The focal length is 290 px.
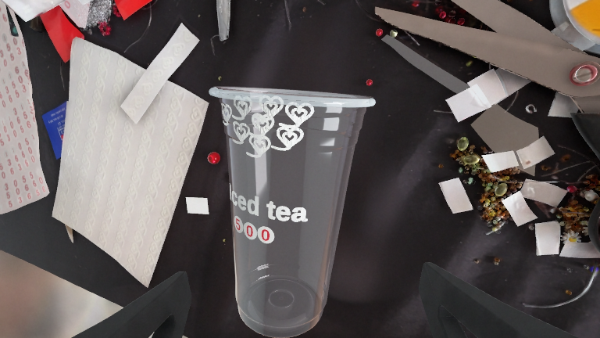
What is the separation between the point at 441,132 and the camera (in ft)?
0.582

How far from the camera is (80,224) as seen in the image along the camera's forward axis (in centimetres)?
30.7

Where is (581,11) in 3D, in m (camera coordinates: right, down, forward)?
(0.133, -0.074, 0.135)

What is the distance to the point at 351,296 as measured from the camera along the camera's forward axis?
21.6 cm

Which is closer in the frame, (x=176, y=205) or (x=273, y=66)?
(x=273, y=66)

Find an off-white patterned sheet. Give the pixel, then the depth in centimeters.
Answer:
(147, 158), 26.3 centimeters

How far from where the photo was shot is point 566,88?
5.69 inches

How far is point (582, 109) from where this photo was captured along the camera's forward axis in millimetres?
145

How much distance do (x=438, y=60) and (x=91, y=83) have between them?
289 mm

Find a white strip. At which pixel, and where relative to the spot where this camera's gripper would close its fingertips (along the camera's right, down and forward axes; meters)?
[184,37], offset (-0.093, -0.147, 0.117)

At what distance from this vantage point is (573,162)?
0.157 meters

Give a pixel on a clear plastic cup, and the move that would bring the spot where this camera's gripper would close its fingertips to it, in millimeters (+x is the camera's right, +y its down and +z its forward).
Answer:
(310, 154), offset (4, -50, 26)

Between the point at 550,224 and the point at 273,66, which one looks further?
the point at 273,66

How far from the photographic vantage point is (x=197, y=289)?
0.269 meters

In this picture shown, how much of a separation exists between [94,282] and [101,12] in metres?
0.279

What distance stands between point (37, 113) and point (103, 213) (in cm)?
13.4

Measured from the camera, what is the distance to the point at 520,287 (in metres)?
0.176

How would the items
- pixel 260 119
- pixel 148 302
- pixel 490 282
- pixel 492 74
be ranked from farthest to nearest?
pixel 490 282
pixel 492 74
pixel 260 119
pixel 148 302

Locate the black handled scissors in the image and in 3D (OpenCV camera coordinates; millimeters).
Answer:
(521, 47), at (115, -63, 149)

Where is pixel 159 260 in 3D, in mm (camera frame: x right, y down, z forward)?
(-137, 89, 281)

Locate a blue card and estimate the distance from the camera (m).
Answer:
[51,123], 0.302 m

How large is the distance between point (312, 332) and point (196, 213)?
13.9 centimetres
